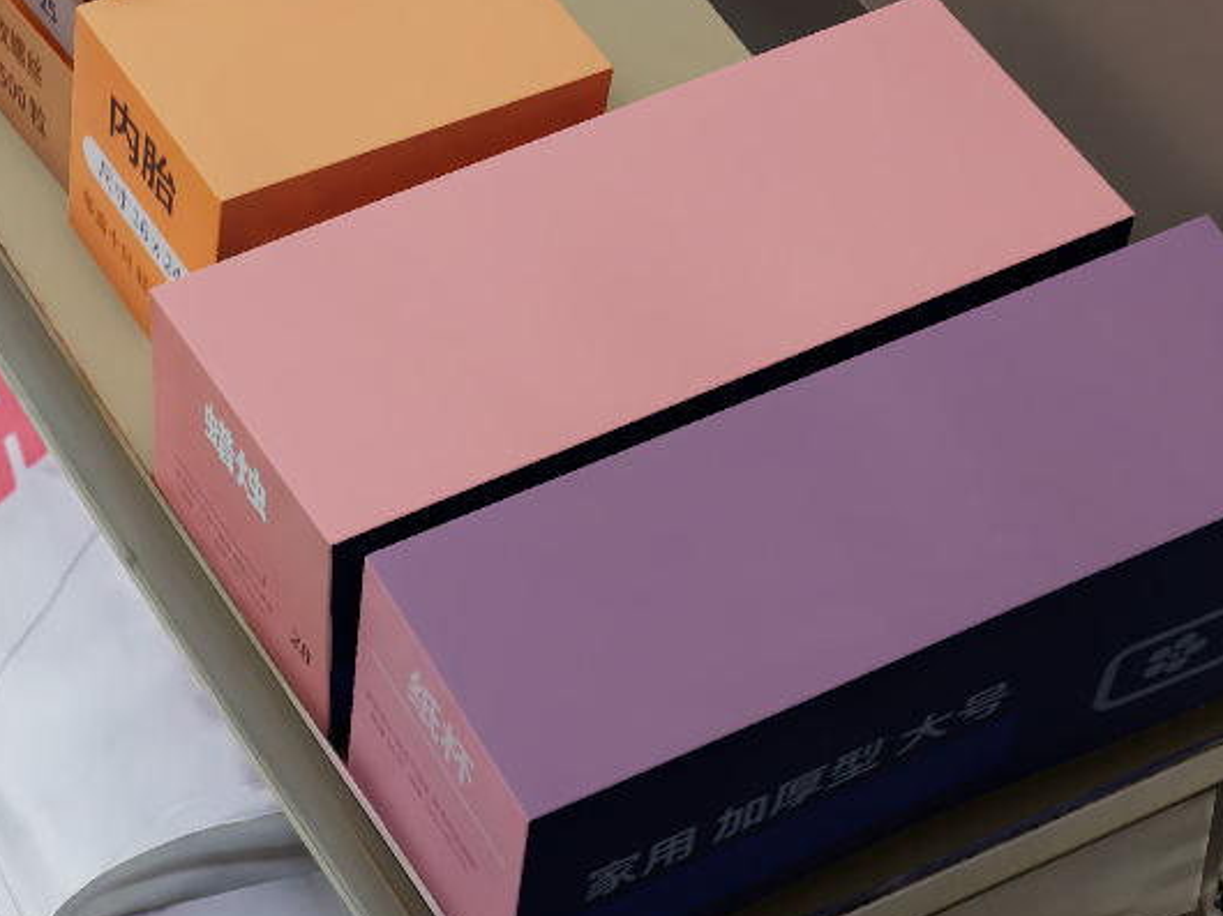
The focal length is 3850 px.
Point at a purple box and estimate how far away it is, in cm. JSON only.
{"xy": [824, 633], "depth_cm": 103.7}
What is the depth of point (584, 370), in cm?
108.5
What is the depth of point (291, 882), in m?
1.236
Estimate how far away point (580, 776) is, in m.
1.009
